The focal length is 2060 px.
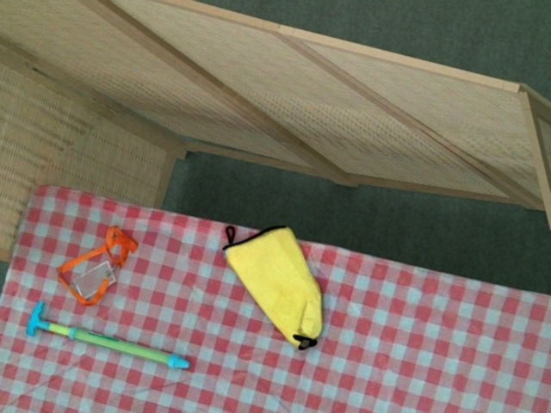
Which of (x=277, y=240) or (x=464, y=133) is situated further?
(x=277, y=240)

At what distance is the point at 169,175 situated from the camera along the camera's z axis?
17.759 feet

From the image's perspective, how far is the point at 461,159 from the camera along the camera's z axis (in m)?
4.543

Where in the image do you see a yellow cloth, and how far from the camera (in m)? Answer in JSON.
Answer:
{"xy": [274, 268], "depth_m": 4.502}

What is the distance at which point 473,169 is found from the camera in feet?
15.241

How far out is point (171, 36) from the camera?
13.469 feet

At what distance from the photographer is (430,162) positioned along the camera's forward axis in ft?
15.629

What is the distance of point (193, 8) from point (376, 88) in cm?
43.7

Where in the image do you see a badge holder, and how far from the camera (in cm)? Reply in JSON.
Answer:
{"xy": [89, 288], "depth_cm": 467.6}

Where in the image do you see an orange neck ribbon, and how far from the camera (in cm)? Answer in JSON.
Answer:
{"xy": [126, 241], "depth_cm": 465.5}

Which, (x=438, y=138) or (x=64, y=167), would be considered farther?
(x=64, y=167)

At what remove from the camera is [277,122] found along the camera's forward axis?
4.748 metres

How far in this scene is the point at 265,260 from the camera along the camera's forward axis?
4.513 meters

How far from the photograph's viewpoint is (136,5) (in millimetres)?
3894

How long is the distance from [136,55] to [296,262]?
0.576 metres

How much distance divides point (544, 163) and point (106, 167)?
195.6 centimetres

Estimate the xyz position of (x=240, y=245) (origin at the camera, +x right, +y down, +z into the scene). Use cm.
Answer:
(-7.7, 8.6, 453.6)

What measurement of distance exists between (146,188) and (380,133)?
981 millimetres

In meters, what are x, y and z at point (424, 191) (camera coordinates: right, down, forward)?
(0.371, -0.038, 5.145)

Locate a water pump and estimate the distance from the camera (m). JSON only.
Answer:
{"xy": [140, 350], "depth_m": 4.575}

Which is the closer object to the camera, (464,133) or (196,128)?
(464,133)
